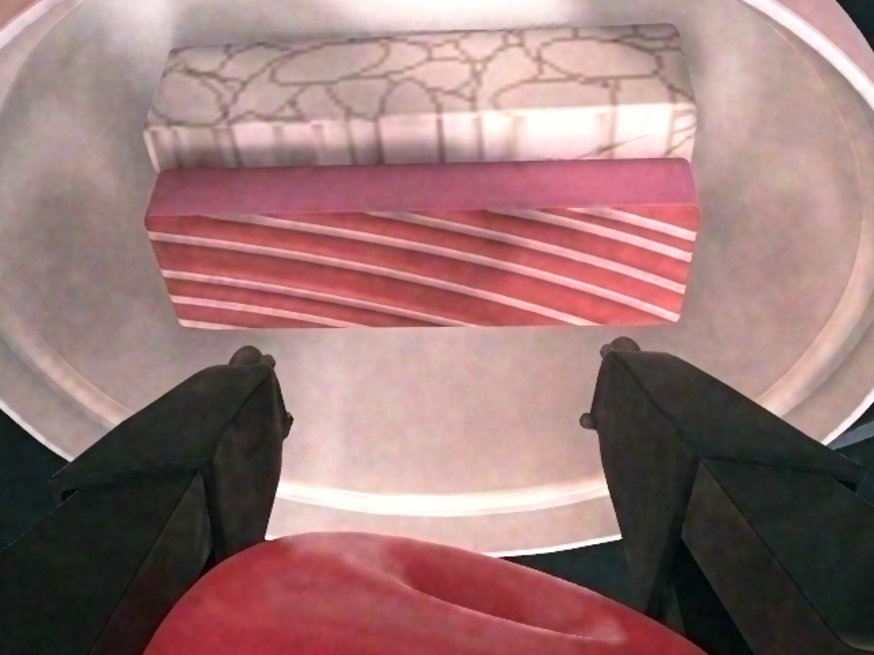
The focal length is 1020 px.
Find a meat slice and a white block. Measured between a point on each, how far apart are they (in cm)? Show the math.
Meat slice: pixel (515, 255), depth ~ 14.1 cm
White block: pixel (435, 96), depth ~ 14.0 cm
Gap across the image ~ 2.5 cm
Depth gap = 14.1 - 14.0 = 0.1 cm
Distance = sqrt(gap across the image**2 + depth gap**2) = sqrt(2.5**2 + 0.1**2) = 2.5 cm
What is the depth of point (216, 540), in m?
0.10
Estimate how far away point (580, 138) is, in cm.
13.9
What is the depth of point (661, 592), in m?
0.10
